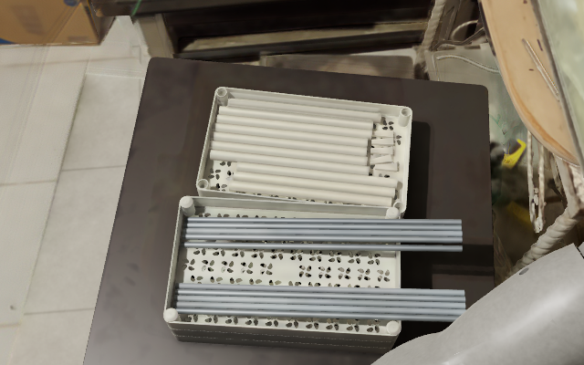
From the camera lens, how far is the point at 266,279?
1000mm

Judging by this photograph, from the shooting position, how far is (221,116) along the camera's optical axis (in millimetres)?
1139

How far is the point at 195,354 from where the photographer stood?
1.026 meters

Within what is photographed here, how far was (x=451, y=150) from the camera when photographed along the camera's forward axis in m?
1.172

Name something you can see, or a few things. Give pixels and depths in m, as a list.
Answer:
- off-white plastic tray (212,204): 1.041 m

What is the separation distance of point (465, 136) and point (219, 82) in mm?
422

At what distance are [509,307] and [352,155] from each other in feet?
1.655

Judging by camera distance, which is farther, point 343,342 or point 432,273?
point 432,273

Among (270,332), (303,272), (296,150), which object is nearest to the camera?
(270,332)

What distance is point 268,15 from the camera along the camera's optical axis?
79.83 inches

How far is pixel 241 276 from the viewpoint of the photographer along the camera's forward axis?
1.003 metres

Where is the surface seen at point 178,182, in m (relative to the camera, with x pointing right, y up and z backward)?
(-0.180, -0.001, -1.146)

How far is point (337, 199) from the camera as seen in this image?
107.7cm

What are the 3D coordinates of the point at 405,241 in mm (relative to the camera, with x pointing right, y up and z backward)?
(155, -80, -985)

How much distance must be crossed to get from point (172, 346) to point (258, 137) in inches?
13.34

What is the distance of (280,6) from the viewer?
2000 mm

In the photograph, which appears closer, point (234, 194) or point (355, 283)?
point (355, 283)

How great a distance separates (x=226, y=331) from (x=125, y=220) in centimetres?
26.8
